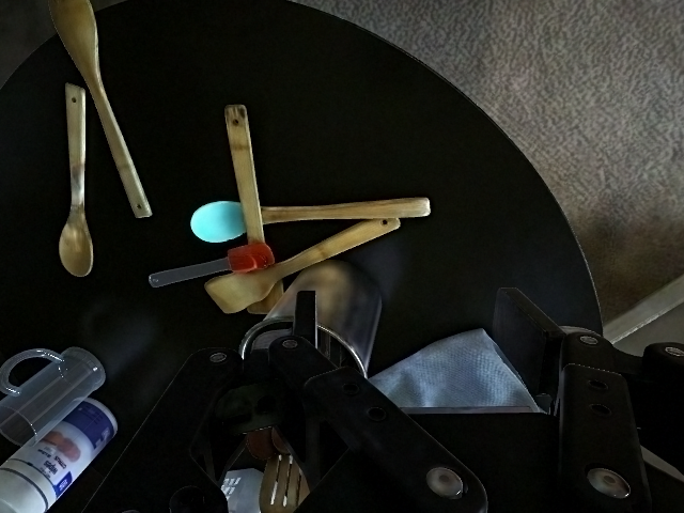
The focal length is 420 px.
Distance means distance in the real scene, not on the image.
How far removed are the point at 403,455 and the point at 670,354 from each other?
0.08 m

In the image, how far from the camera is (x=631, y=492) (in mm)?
65

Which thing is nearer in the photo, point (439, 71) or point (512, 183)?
point (512, 183)

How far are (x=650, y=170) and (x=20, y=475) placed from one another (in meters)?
1.49

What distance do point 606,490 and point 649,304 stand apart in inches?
55.19

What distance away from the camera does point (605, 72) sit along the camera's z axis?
104.7 cm

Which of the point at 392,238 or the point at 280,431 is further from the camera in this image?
the point at 392,238

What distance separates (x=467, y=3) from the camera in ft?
3.45

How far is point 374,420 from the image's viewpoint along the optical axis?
0.08m

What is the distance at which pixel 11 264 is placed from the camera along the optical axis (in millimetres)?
718

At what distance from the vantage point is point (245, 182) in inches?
20.39

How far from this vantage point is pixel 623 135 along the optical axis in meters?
1.09

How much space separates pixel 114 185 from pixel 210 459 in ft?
1.99

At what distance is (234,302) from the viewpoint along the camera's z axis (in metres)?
0.61

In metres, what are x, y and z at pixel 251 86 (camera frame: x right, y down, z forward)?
(-0.107, -0.201, 0.495)

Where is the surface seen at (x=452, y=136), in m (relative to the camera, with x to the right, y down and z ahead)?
(0.120, -0.131, 0.468)

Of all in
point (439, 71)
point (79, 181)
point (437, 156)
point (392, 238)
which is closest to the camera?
point (437, 156)
